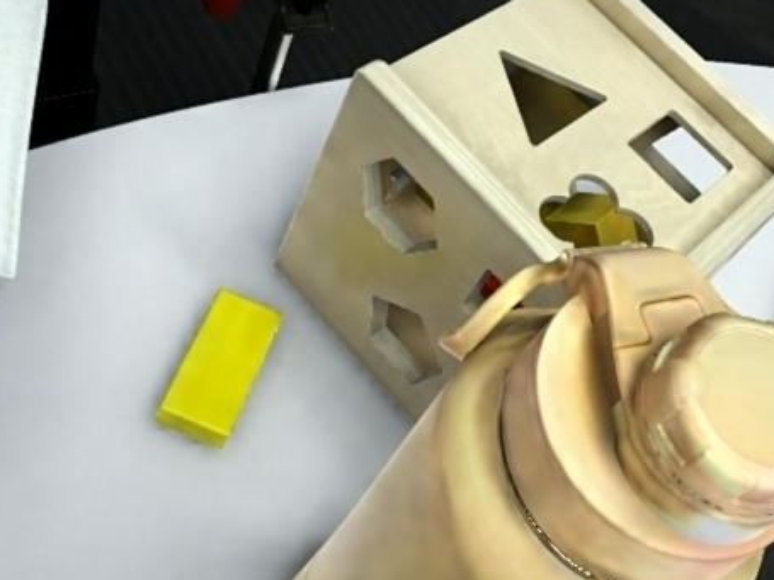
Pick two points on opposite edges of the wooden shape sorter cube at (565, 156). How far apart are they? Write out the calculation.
Physical size ~ 20.3 cm
Opposite edges: (302, 297), (720, 75)
Size in the image = sqrt((720 - 302)**2 + (297 - 75)**2) = 473 px
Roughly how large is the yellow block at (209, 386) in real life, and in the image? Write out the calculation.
Physical size ~ 6.1 cm
Opposite edges: (188, 435), (248, 299)
Size in the image = sqrt((248 - 188)**2 + (435 - 299)**2) = 149 px
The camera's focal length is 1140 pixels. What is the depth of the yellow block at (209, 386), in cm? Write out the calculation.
Distance from the camera = focal length * physical size / size in the image = 1140 * 6.1 / 149 = 46.7 cm
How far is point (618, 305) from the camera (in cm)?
25.3
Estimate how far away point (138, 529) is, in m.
0.426
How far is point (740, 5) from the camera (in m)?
2.032
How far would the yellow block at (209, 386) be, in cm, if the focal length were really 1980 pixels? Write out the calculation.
Distance from the camera = focal length * physical size / size in the image = 1980 * 6.1 / 149 = 81.1 cm
